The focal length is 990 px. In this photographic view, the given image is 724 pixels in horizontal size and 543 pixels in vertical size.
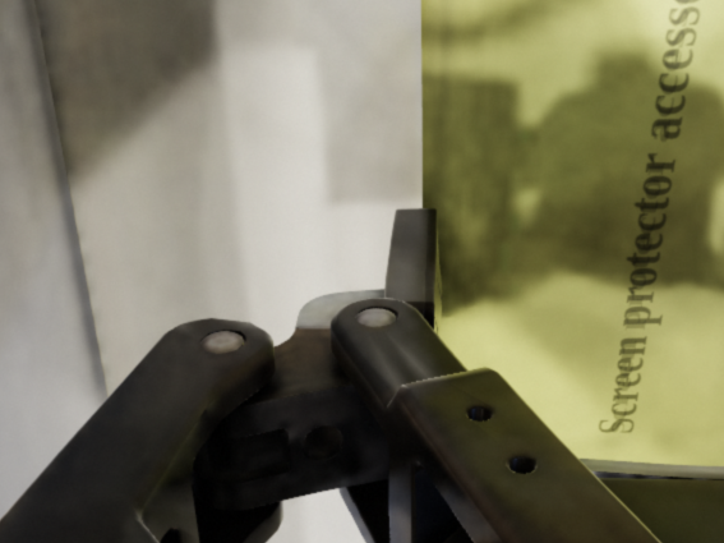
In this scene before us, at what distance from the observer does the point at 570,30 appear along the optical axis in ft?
0.48

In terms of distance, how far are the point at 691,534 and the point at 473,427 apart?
0.02 metres

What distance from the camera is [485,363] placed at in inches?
6.91

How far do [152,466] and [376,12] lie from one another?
0.18m

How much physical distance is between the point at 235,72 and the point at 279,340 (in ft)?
0.27

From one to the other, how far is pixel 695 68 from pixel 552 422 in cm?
6.9

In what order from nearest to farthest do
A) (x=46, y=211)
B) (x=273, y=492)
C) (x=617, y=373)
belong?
(x=273, y=492), (x=617, y=373), (x=46, y=211)

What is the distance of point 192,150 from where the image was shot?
0.888 ft

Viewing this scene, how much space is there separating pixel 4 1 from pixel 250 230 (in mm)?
86

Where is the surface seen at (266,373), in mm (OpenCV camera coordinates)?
(-11, 12, 118)

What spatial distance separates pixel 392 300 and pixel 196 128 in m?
0.15

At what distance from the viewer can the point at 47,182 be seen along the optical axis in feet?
0.85

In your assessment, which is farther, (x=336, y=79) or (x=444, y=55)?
(x=336, y=79)

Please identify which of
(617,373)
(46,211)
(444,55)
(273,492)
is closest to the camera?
(273,492)

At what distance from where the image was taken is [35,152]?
0.820 feet

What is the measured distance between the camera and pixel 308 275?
0.947 feet

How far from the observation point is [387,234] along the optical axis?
0.28m

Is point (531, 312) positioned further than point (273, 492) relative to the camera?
Yes

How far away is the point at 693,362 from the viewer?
0.17 metres

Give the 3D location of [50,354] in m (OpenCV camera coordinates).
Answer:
(-0.076, 0.020, 0.250)

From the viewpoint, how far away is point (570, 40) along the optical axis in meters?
0.15

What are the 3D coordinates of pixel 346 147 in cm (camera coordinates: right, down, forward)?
(-0.4, -3.4, 27.4)
